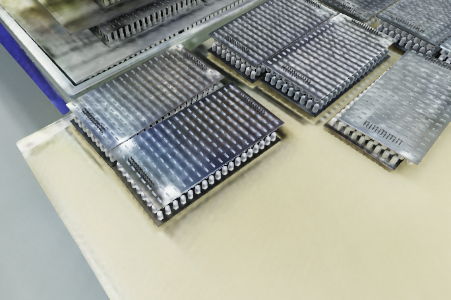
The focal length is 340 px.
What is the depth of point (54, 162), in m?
0.30
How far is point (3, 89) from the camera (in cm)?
151.0
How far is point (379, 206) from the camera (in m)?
0.27
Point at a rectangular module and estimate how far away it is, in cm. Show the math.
Position in the image: (402, 123)
Opposite edges: (377, 80), (443, 130)
Apparent size = √((443 − 377)² + (130 − 80)²) = 83 px
Physical size ≈ 7.0 cm
Distance = focal length × physical size ÷ apparent size = 340 × 7.0 ÷ 83 = 28.7 cm
